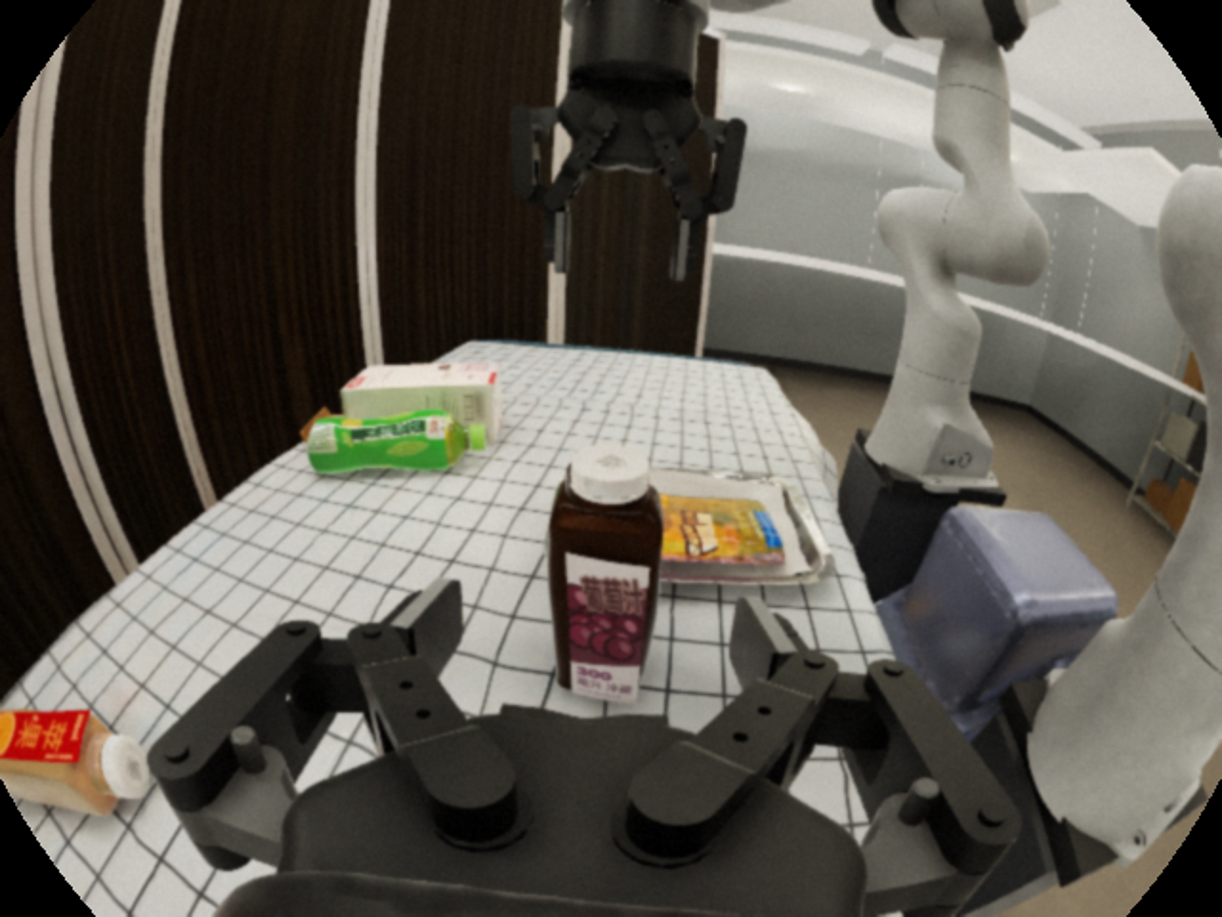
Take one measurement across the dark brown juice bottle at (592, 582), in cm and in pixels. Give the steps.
Real size ~ 5.9 cm
Edge pixels: (548, 579), (660, 587)
Size in the image = sqrt((660 - 548)**2 + (587 - 579)**2) = 112 px
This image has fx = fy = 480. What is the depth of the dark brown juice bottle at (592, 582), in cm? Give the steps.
Distance from the camera = focal length * real size / size in the image = 480 * 5.9 / 112 = 25.3 cm
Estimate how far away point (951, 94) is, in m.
0.357
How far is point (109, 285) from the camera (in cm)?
44.1
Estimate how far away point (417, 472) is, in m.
0.522
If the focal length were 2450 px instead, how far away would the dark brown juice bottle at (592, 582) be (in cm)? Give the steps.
Distance from the camera = focal length * real size / size in the image = 2450 * 5.9 / 112 = 129.1 cm
